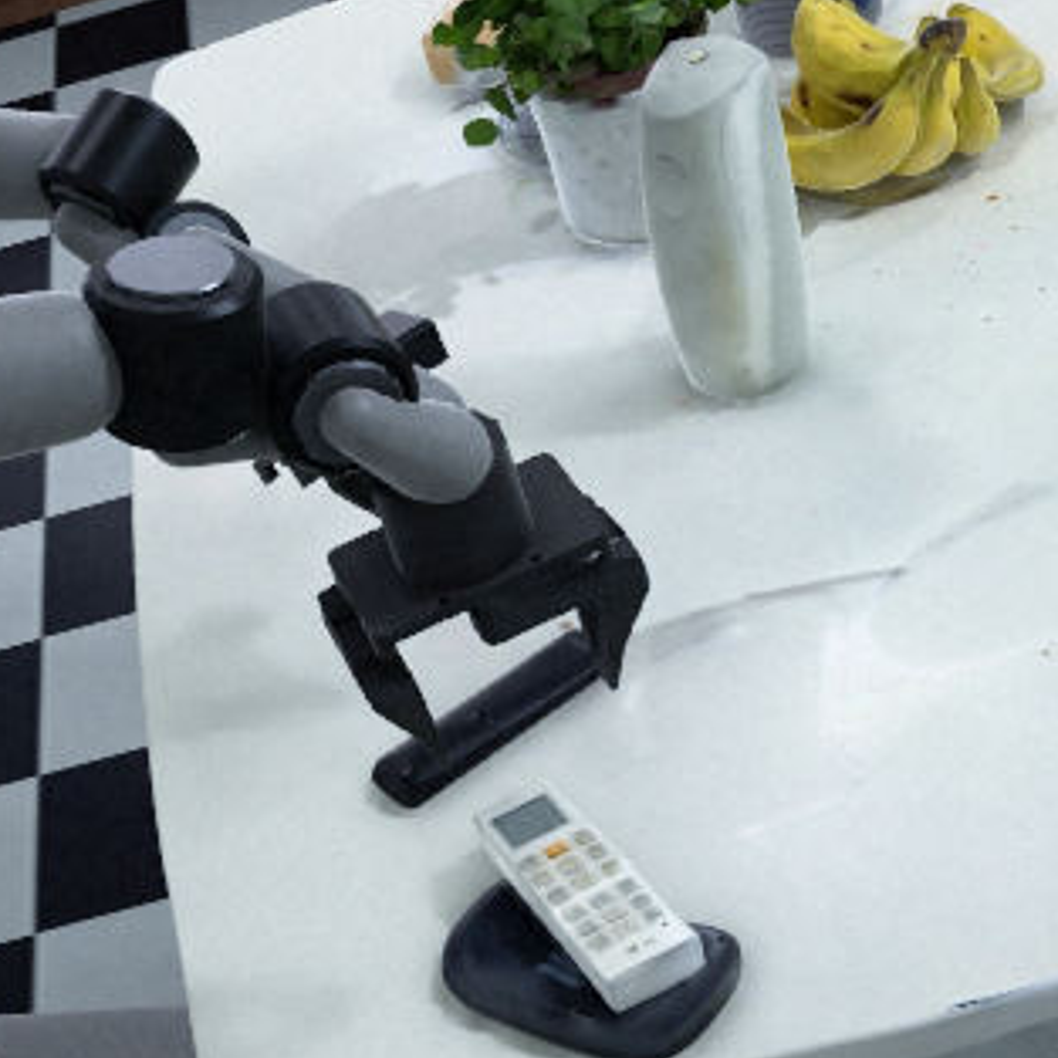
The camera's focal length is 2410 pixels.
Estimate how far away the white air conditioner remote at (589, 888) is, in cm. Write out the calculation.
True size ≈ 4.7 cm
Endpoints: (544, 925), (624, 861)
Size in pixels = √((624 − 544)² + (925 − 861)²) = 102 px
Distance from the camera = focal length × true size ÷ size in pixels = 2410 × 4.7 ÷ 102 = 111.0 cm
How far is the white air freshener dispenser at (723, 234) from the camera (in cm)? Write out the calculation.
True size ≈ 20.8 cm
Endpoints: (691, 37), (751, 398)
Size in pixels = √((751 − 691)² + (398 − 37)²) = 366 px
Distance from the camera = focal length × true size ÷ size in pixels = 2410 × 20.8 ÷ 366 = 137.0 cm
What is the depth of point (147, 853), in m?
2.333
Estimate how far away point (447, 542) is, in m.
0.921
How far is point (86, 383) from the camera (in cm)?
82.7
